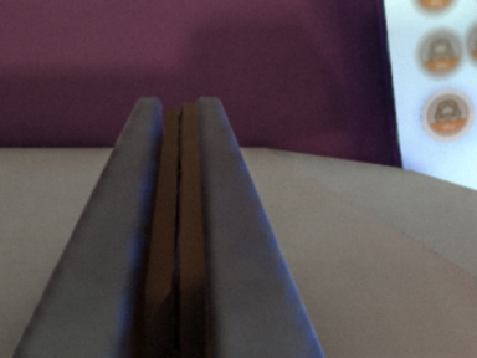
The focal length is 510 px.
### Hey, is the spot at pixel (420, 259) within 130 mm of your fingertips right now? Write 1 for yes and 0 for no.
1

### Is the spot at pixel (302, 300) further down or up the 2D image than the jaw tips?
Down.

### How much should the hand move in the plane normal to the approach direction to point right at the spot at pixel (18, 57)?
116 mm left, 39 mm down.

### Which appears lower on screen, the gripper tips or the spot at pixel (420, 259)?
The spot at pixel (420, 259).

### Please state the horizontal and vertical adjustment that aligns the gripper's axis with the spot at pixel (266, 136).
59 mm right, 90 mm down.

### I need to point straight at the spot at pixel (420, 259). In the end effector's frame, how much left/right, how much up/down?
52 mm right, 26 mm down.

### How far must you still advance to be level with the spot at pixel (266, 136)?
264 mm.

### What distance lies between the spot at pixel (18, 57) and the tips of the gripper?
306 mm.

